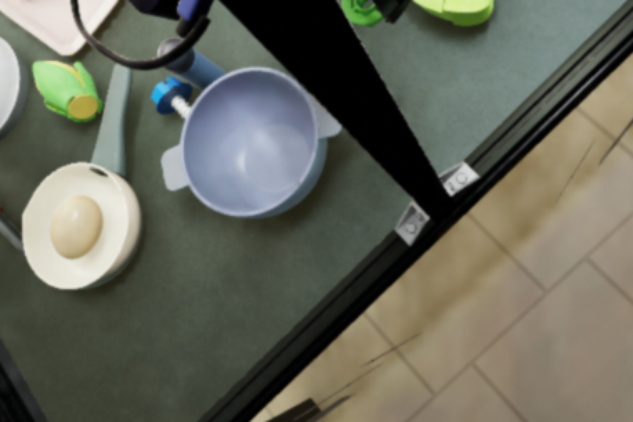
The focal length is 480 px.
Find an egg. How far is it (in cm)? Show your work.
Location: (71, 244)
Edges: (76, 195), (76, 258)
Size in the image = 258 - 195 = 63 px
True size: about 5.7 cm
Distance = focal length * true size / size in the image = 480 * 5.7 / 63 = 43.4 cm
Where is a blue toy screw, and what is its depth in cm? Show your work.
Location: (162, 94)
Edges: (152, 92), (189, 99)
Size in the image = sqrt((189 - 152)^2 + (99 - 92)^2) = 38 px
True size: about 3.4 cm
Distance = focal length * true size / size in the image = 480 * 3.4 / 38 = 42.9 cm
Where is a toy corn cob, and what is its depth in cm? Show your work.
Location: (80, 94)
Edges: (56, 61), (79, 121)
Size in the image = sqrt((79 - 56)^2 + (121 - 61)^2) = 64 px
True size: about 6.1 cm
Distance = focal length * true size / size in the image = 480 * 6.1 / 64 = 45.8 cm
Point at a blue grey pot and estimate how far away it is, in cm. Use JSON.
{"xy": [274, 151], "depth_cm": 43.0}
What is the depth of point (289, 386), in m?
1.201
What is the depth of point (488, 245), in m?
1.124
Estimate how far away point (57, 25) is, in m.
0.510
